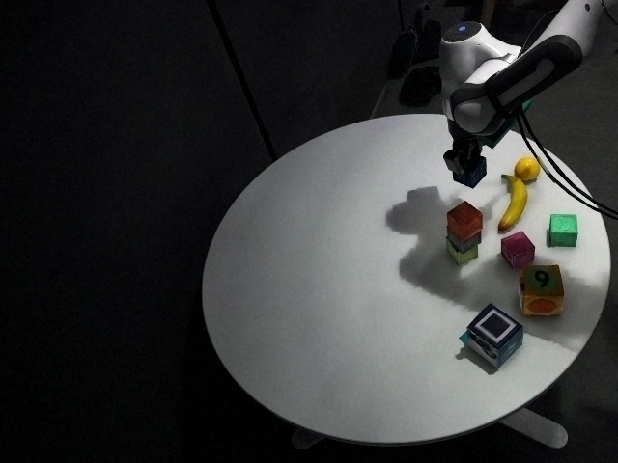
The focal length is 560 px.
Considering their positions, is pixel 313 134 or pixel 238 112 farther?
pixel 313 134

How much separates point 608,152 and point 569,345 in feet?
5.018

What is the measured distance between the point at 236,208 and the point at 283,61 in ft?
2.167

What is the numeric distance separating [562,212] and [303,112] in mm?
1135

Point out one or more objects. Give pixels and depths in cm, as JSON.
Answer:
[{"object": "pink cube", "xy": [520, 247], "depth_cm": 124.0}, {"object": "orange block", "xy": [545, 293], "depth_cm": 112.4}, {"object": "gray cube", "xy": [473, 238], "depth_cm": 124.4}, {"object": "blue cube", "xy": [476, 177], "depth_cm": 124.1}, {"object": "orange cube", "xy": [464, 212], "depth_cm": 120.0}]

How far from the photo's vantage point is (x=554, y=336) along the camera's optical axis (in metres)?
1.144

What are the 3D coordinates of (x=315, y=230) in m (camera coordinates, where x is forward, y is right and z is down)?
(1.495, 0.017, -0.004)

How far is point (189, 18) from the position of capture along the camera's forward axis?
4.977 ft

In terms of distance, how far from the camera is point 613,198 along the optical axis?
7.197 ft

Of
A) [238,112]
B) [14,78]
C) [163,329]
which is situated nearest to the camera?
[14,78]

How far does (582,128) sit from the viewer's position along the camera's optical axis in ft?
8.081

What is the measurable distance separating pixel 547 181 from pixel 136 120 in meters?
1.040

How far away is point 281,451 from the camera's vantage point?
187.9 cm

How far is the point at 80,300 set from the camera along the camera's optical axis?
4.257ft

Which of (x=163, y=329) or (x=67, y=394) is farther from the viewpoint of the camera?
(x=163, y=329)

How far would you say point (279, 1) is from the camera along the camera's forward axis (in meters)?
1.907

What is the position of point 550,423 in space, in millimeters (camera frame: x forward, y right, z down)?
(1716, 744, 593)

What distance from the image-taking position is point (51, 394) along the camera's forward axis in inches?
49.47
